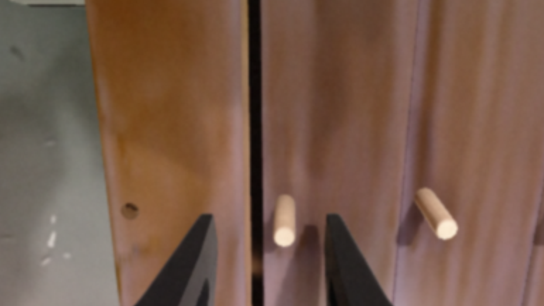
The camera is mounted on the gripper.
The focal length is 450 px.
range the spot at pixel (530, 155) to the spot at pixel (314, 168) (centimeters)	6
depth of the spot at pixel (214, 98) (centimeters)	12
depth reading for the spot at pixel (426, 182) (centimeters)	13
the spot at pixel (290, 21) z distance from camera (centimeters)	11
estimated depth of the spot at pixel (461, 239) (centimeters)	13
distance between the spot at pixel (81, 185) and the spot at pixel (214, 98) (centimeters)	109
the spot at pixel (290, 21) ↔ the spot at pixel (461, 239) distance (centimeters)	8
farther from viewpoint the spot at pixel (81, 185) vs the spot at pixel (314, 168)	spot at pixel (81, 185)
